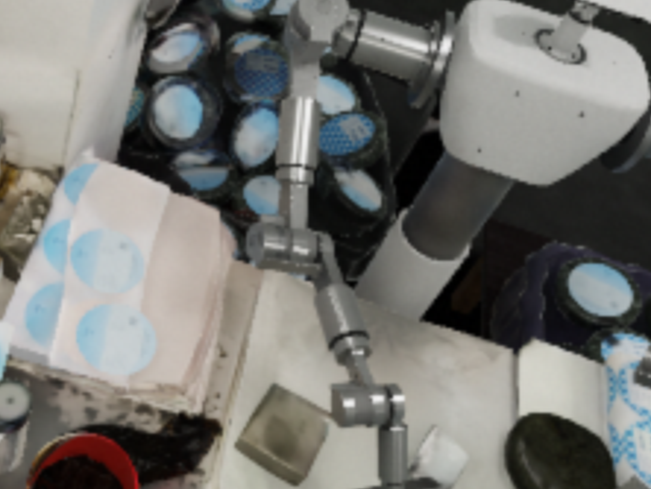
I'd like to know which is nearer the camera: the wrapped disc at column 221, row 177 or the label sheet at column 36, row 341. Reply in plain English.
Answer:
The nearer to the camera, of the wrapped disc at column 221, row 177 and the label sheet at column 36, row 341, is the label sheet.
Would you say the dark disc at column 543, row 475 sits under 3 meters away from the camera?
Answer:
Yes
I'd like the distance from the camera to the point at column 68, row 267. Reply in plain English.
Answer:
The z-distance from the camera to the point at column 68, row 267 is 1.64 meters.
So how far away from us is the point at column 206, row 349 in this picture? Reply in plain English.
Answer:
The distance between the lens and the point at column 206, row 349 is 1.62 meters.
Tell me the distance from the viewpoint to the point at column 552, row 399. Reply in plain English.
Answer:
The depth of the point at column 552, row 399 is 1.90 meters.
